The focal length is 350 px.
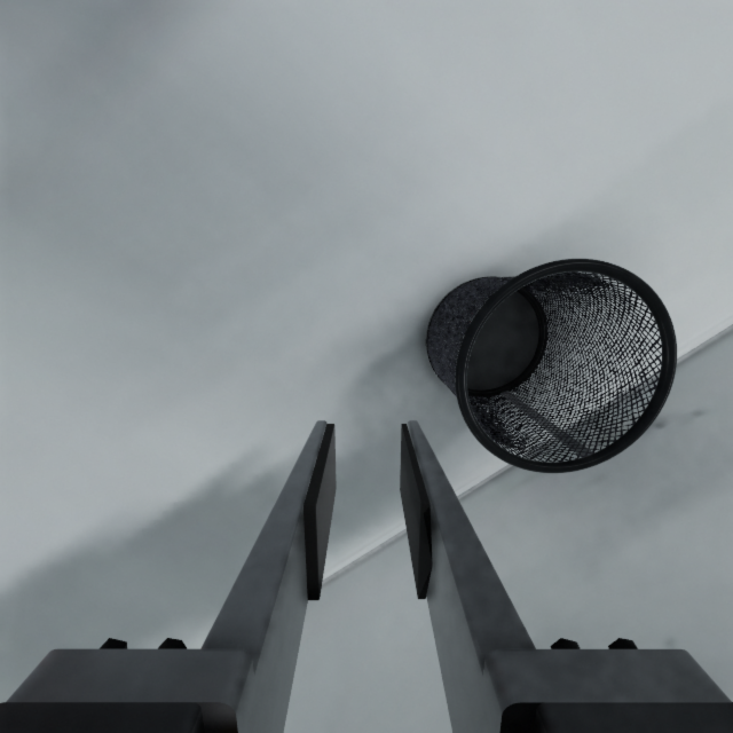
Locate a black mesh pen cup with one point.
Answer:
(495, 341)

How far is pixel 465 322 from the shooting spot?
0.166 meters

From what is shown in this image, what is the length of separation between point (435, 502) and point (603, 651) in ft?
0.133

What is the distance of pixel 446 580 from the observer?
0.224ft

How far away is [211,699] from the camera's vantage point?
40 millimetres

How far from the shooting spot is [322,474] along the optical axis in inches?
3.80

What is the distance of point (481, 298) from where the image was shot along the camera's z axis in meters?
0.169

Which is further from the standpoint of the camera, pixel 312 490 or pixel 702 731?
pixel 312 490

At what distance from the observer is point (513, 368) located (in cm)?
24.6

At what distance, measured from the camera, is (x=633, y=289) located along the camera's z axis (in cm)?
13.9

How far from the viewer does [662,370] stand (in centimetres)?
14.9

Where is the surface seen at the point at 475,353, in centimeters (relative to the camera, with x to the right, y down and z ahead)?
(7.7, -0.9, 24.3)

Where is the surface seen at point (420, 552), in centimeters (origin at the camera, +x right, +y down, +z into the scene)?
(1.4, 4.6, 8.6)

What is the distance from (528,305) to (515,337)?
0.023m

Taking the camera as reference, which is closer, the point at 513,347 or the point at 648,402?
the point at 648,402

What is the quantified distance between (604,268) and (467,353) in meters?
0.061

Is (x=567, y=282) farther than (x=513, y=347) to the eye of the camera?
No

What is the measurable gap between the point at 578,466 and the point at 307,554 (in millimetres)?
131
